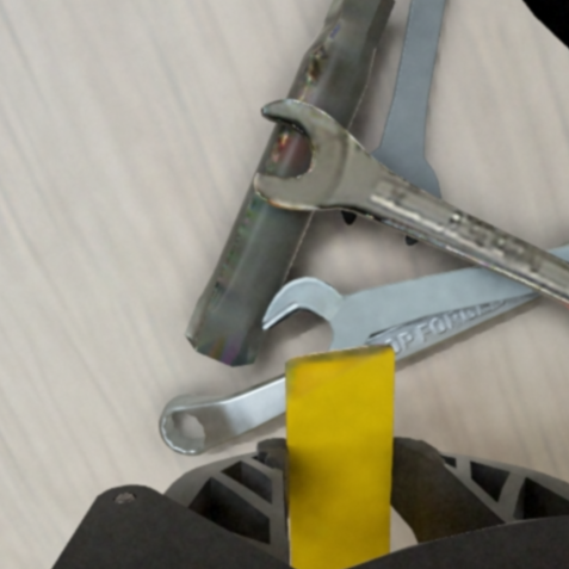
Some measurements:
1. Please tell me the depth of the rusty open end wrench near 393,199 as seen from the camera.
Roughly 15.9 centimeters.
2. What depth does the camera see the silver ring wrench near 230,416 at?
Roughly 18.1 centimeters.
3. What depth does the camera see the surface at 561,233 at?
Roughly 18.5 centimeters.
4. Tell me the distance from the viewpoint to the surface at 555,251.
Roughly 17.2 centimeters.
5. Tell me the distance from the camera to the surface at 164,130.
Roughly 18.2 centimeters.
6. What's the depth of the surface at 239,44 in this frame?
Roughly 17.7 centimeters.
